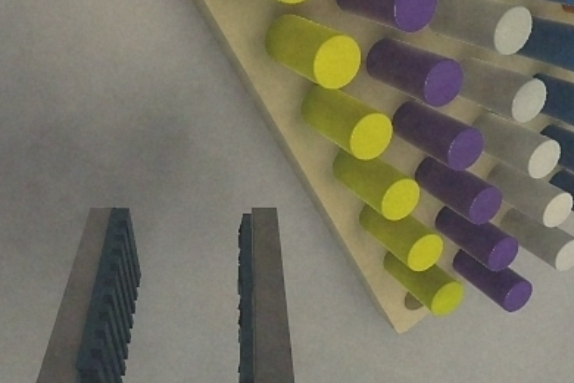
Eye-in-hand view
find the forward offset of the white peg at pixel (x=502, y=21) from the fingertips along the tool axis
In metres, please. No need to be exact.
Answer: 0.06
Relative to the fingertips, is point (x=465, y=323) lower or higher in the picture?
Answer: lower
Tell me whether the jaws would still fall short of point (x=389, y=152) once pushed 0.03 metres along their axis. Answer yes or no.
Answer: yes
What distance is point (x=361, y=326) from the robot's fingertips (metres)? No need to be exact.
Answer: 0.15
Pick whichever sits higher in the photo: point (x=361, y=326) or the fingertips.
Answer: the fingertips
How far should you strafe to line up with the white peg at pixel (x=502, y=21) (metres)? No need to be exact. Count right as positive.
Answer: 0.09
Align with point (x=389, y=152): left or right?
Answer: right
